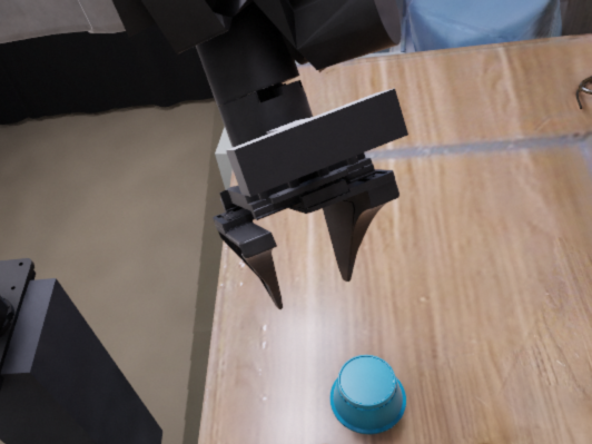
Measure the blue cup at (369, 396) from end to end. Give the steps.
True size ≈ 7.6 cm
Edge pixels: (352, 430), (387, 361)
Size in the image = sqrt((387 - 352)^2 + (430 - 361)^2) = 77 px
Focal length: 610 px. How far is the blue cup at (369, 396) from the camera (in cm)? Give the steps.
Distance from the camera = focal length * true size / size in the image = 610 * 7.6 / 77 = 60.2 cm
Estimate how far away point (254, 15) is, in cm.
36.2
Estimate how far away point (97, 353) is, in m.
0.918
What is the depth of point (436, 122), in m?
0.847
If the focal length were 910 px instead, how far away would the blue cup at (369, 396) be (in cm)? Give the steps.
Distance from the camera = focal length * true size / size in the image = 910 * 7.6 / 77 = 89.8 cm
